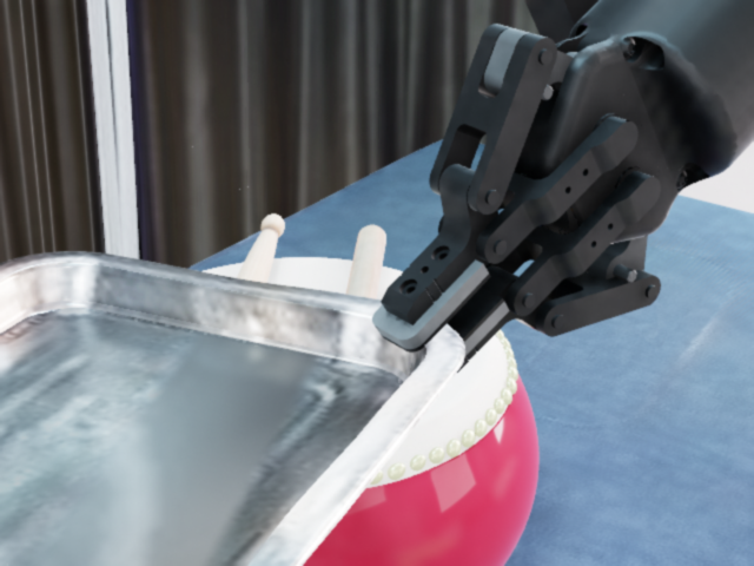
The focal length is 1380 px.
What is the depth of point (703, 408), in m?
0.855
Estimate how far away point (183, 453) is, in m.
0.414
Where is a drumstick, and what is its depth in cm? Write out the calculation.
Position in the image: (369, 261)
Edges: (353, 258), (382, 263)
Size in pixels = √((382 − 353)² + (263 − 258)²) = 29 px
Actual size ≈ 1.5 cm
Depth = focal length × actual size ÷ size in pixels = 1380 × 1.5 ÷ 29 = 71.4 cm
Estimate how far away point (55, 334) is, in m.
0.487
